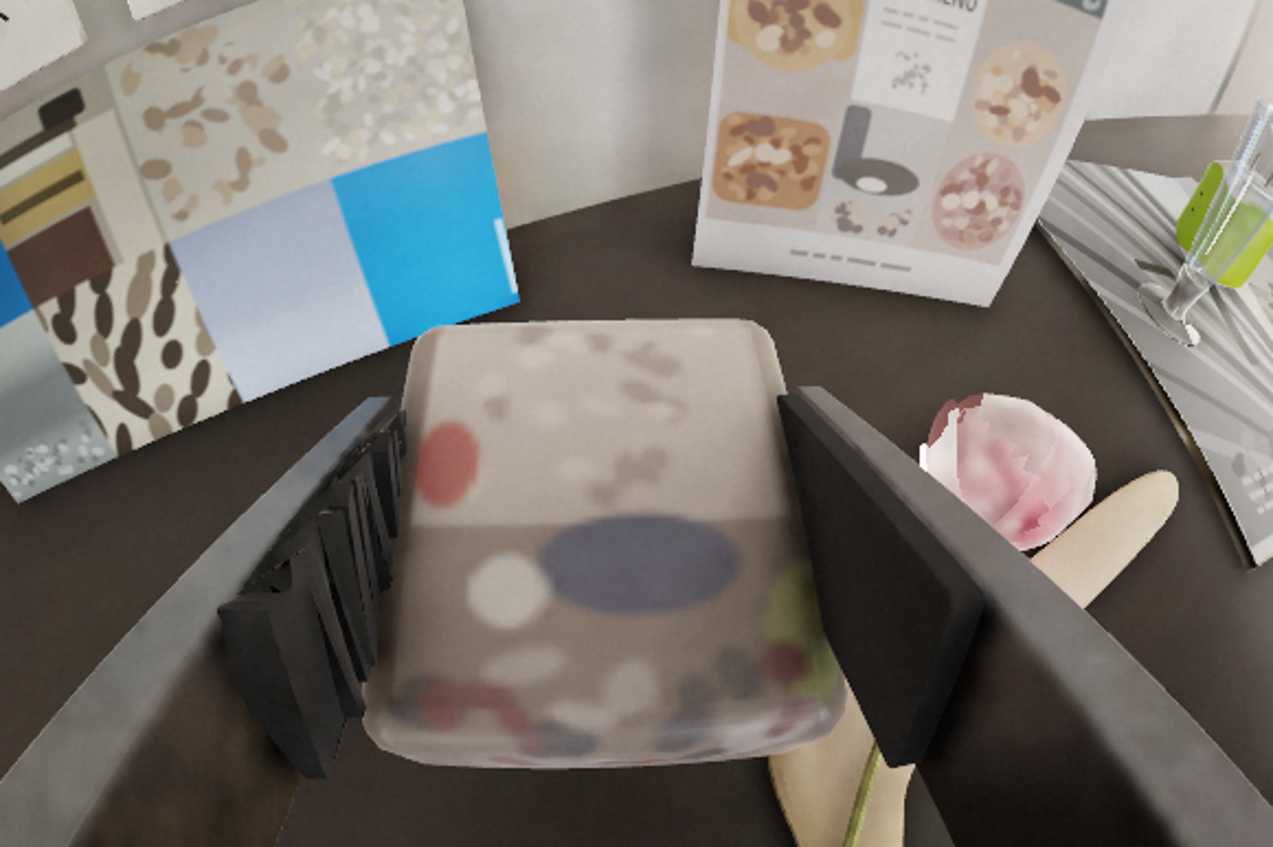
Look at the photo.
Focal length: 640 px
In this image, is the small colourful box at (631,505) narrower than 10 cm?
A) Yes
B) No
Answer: A
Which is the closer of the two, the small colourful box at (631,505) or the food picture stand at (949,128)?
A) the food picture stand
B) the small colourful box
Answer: B
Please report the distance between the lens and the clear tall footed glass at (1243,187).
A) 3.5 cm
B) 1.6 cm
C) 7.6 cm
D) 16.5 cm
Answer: D
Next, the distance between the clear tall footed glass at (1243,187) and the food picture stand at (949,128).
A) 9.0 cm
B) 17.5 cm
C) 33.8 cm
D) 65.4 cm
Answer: B
